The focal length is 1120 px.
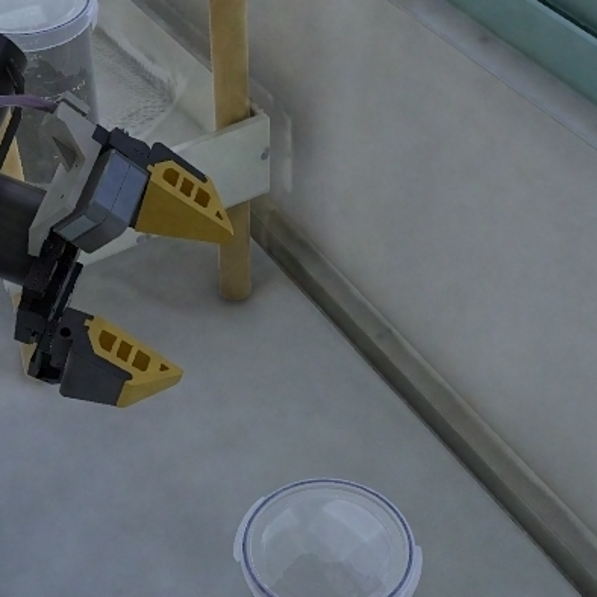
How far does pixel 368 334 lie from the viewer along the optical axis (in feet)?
3.064

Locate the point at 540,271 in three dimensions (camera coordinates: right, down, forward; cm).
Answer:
(15.5, -1.6, 74.0)

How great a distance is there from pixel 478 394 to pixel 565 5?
294 millimetres

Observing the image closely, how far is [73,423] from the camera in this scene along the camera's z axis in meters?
0.888

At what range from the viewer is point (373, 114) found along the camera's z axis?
0.852m

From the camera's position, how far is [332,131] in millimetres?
915

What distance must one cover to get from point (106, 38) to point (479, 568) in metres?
0.629

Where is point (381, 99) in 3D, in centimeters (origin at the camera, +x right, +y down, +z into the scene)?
(5.9, -14.4, 83.6)

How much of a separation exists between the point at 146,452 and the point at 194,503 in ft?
0.213

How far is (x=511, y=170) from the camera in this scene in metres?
0.730

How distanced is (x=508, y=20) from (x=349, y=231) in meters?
0.265

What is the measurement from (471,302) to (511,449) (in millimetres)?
117

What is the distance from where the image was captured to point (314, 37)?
0.889 m

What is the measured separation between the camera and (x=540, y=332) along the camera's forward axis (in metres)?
0.762

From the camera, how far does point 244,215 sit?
3.111 feet

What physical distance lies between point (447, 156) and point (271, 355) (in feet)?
0.818

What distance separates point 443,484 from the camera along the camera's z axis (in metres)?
0.848

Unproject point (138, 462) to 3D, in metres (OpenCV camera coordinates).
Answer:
(-0.124, 0.127, 0.858)
